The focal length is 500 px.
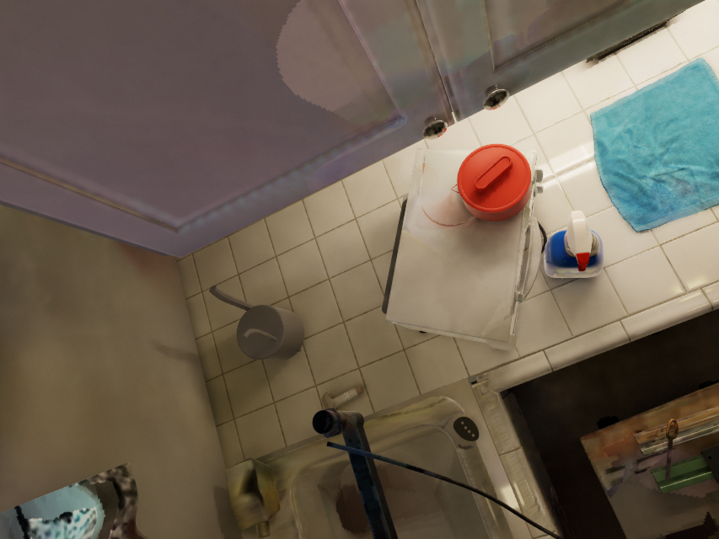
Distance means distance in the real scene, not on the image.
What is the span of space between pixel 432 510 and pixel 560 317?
0.569 metres

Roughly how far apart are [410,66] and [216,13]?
7.85 inches

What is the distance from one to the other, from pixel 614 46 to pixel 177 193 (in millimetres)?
955

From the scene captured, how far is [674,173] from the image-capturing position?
3.141 ft

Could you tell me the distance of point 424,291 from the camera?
2.893 feet

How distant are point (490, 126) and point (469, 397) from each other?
0.601 metres

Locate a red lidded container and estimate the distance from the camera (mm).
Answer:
(480, 184), 814 mm

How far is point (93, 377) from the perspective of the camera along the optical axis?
0.938 meters

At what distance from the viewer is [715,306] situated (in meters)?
0.889

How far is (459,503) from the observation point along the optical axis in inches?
45.69

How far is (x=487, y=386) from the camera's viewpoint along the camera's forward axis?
0.998 m

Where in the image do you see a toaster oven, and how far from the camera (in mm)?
(437, 246), 891 mm

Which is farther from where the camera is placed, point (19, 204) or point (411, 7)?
point (19, 204)

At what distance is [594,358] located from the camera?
1.773m

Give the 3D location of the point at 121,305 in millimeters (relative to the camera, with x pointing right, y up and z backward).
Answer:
(-505, -77, -1083)

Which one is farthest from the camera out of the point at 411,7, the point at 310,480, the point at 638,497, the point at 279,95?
the point at 310,480

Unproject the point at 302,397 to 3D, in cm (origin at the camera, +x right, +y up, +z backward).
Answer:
(-12.9, -29.3, -113.5)

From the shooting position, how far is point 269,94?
466 millimetres

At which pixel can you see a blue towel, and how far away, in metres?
[669,124], 0.975 metres

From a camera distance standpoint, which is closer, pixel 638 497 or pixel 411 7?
pixel 411 7
